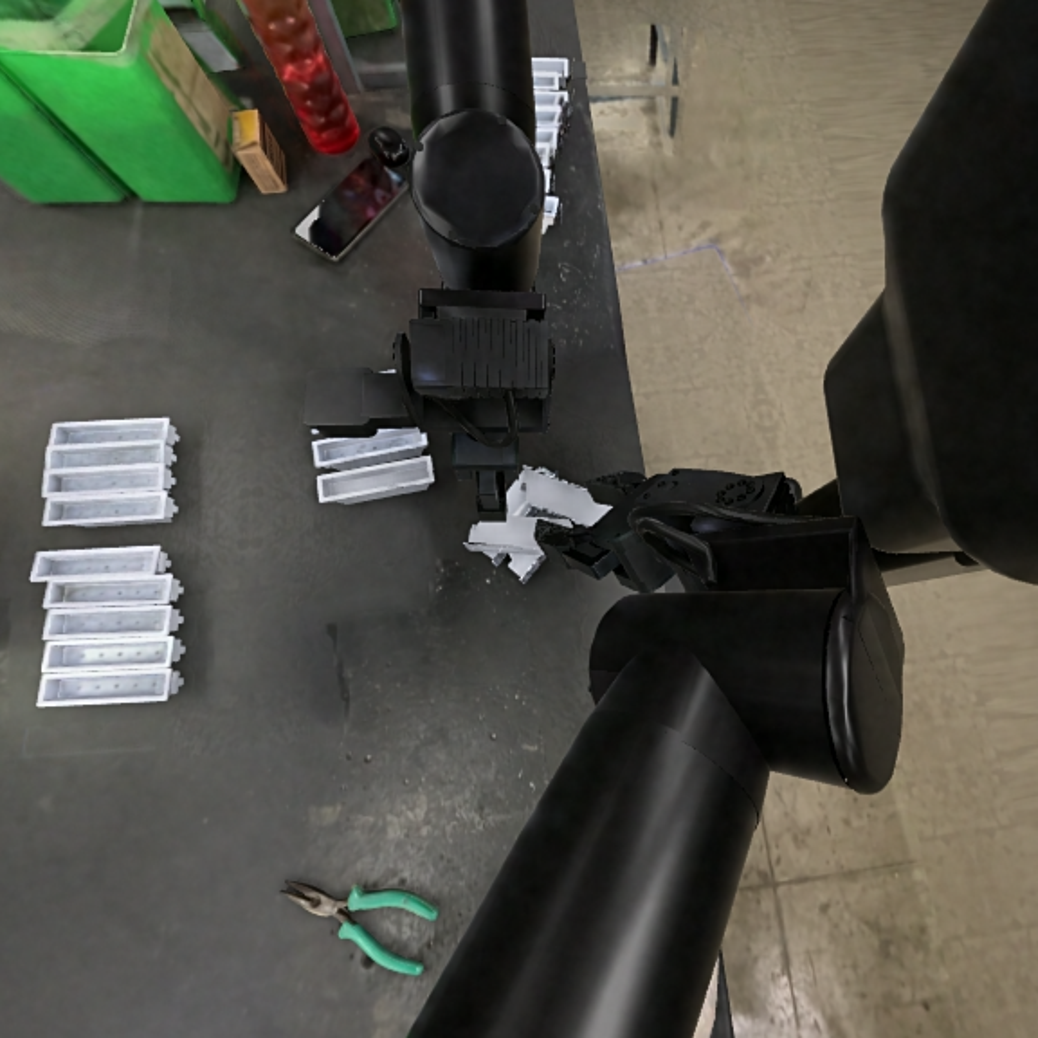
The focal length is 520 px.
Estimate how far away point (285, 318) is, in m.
0.715
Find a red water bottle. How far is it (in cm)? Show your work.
Pixel: (309, 63)
Endpoints: (281, 81), (329, 56)
Span in the image = √((329 − 281)² + (81 − 56)²) = 54 px
Actual span ≈ 7.1 cm
Distance = focal length × actual span ÷ span in the image = 520 × 7.1 ÷ 54 = 68.4 cm
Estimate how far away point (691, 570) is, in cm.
33.1
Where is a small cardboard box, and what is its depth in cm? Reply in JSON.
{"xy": [253, 146], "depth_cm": 69.4}
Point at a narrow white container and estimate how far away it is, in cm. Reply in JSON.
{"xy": [132, 473], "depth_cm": 62.9}
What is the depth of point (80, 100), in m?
0.607
